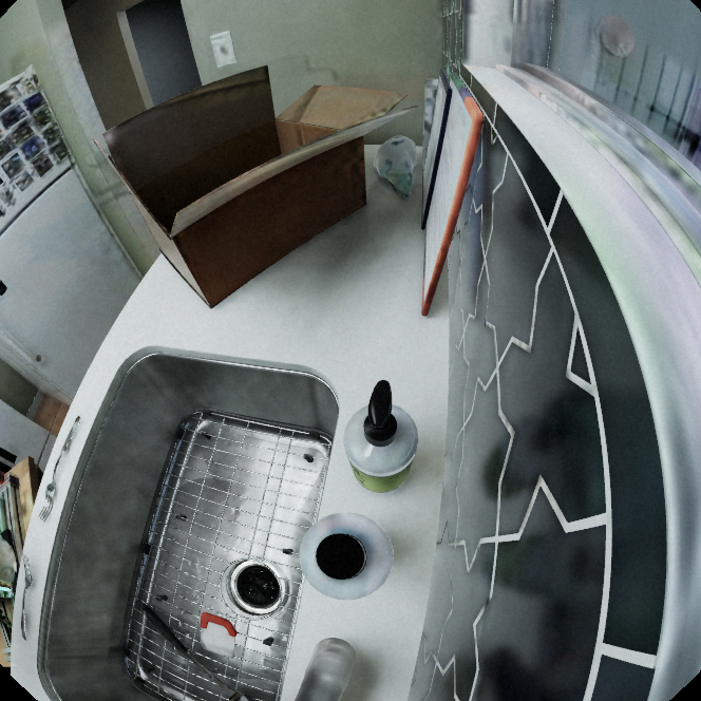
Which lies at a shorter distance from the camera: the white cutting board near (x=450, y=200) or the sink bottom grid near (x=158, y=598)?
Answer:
The white cutting board.
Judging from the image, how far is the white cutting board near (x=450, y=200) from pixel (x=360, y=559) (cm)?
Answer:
36.6 cm.
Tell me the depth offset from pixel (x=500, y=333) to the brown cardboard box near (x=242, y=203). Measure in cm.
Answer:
26.5 cm.
